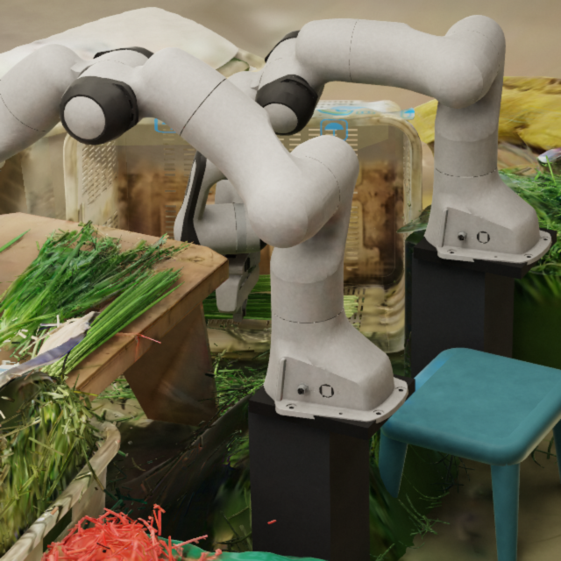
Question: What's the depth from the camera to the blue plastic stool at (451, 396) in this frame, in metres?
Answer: Maybe 3.60 m.

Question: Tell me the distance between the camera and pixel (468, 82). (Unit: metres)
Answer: I'd say 3.54 m.

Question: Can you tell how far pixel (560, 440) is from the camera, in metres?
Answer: About 3.69 m.

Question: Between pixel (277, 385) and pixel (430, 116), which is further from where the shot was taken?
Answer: I think pixel (430, 116).

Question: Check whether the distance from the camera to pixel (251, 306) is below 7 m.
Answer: yes

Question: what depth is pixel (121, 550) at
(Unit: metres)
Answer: I'd say 2.93 m.

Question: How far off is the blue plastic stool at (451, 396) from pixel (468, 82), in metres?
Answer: ~0.53 m

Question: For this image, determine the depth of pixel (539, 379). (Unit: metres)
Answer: Pixel (539, 379) sits about 3.64 m away.

